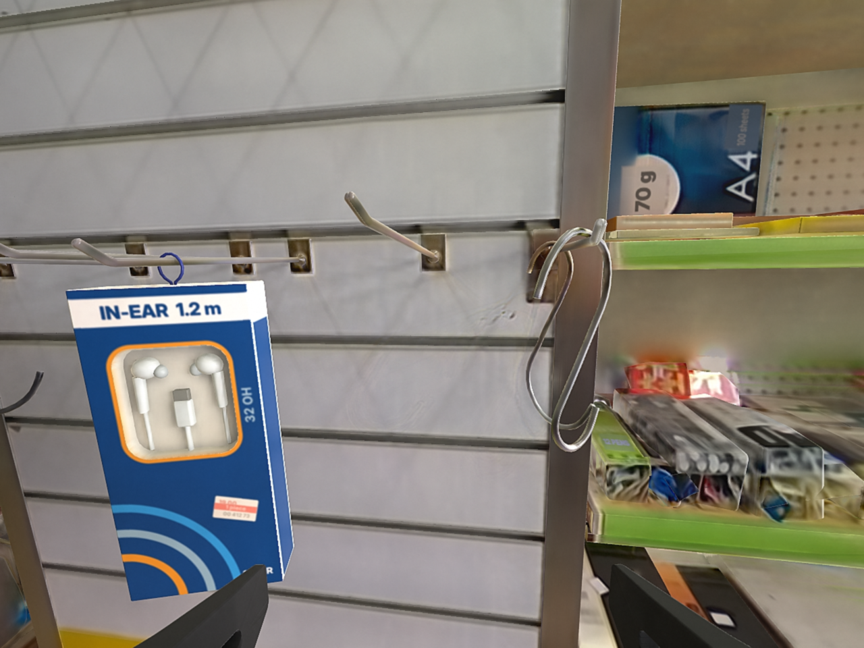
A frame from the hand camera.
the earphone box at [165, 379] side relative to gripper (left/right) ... Left.
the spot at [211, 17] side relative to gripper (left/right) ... Left.
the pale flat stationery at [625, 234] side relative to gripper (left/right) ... Right.
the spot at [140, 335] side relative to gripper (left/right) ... Left.
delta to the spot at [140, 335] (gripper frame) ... Left by 15.7 cm, up by 5.4 cm, forward by 9.7 cm.
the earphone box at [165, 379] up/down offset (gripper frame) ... Up by 2.9 cm.
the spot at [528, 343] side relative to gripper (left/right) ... Right.
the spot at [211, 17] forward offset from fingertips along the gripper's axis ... 26.6 cm.
